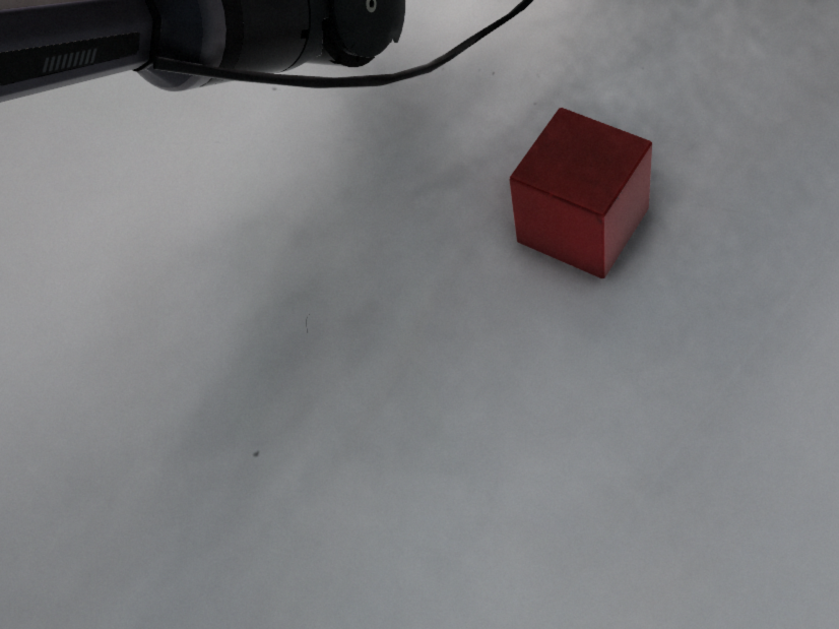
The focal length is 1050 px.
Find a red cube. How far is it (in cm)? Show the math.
Position in the image: (609, 174)
Edge pixels: (551, 257), (608, 125)
Size in the image = sqrt((608 - 551)**2 + (257 - 125)**2) = 144 px
Actual size ~ 6.9 cm
Distance = focal length * actual size / size in the image = 1050 * 6.9 / 144 = 50.3 cm
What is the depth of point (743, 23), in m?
0.59
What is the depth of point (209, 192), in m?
0.56
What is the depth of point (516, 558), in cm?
44.4
